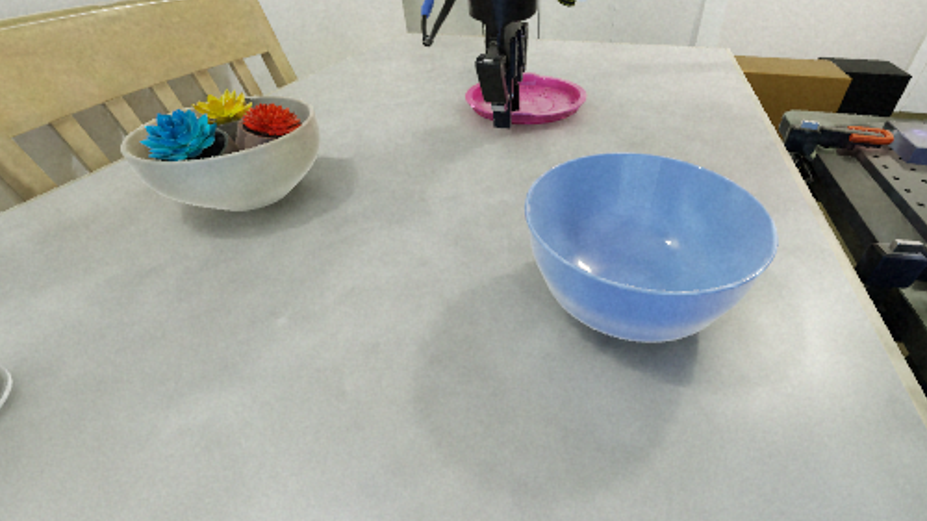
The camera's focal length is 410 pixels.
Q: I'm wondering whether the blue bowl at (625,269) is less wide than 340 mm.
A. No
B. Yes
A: B
